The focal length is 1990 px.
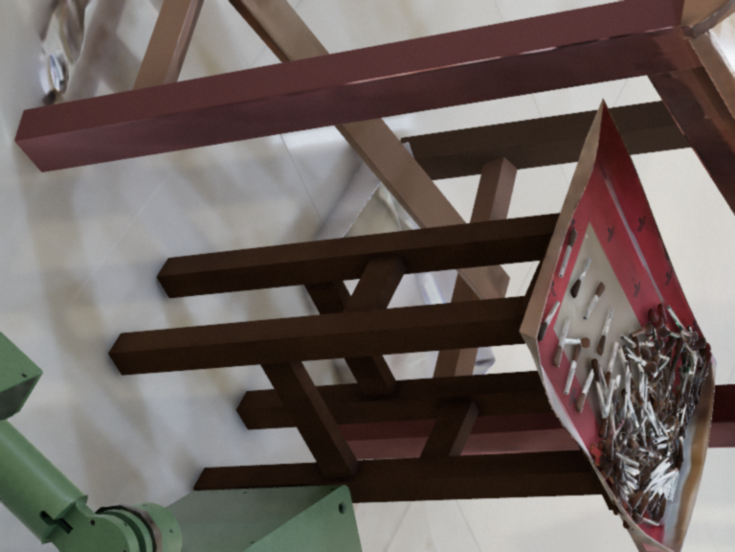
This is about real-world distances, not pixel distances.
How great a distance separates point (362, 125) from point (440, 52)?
0.481 metres

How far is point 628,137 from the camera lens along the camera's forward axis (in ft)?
8.177

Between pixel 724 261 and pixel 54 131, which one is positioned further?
pixel 724 261

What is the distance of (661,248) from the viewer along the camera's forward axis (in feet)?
6.804

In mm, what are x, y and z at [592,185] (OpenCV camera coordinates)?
(221, -89, 1946)

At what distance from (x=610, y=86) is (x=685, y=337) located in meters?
1.268

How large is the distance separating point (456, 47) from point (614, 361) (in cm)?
38.8

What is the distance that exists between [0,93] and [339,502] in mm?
535

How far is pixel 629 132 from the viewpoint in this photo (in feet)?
8.148

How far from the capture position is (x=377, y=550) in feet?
8.304

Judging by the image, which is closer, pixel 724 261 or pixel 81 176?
pixel 81 176

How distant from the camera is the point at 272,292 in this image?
2.379m

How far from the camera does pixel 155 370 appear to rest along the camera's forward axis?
2090 millimetres

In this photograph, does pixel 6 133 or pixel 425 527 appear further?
pixel 425 527

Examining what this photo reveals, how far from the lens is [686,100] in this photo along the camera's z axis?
5.639ft

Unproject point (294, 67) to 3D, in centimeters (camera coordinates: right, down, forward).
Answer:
(-6.8, -19.3, 184.6)

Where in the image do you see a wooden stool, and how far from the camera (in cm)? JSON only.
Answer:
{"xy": [374, 328], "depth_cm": 193.3}

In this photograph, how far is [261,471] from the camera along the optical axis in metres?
2.179
